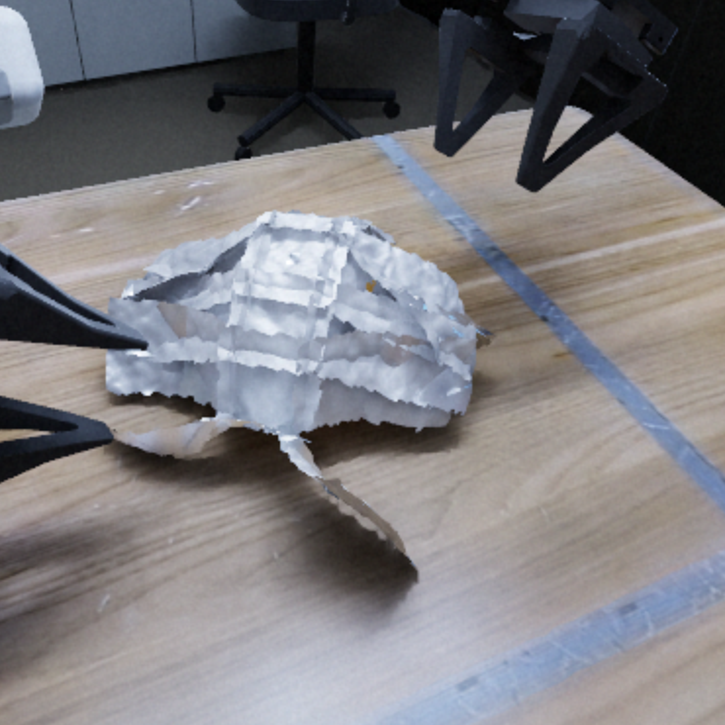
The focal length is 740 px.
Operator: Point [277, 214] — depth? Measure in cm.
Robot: 40.2
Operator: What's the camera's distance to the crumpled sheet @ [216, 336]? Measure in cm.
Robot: 38.9
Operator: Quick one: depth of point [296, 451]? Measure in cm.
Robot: 35.2
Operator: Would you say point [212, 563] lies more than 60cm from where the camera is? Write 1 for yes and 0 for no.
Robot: 0
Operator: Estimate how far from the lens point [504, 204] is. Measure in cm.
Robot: 61.2
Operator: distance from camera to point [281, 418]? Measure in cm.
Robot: 38.5
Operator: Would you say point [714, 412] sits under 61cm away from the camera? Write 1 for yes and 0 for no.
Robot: 1
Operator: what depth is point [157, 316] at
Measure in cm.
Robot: 42.0
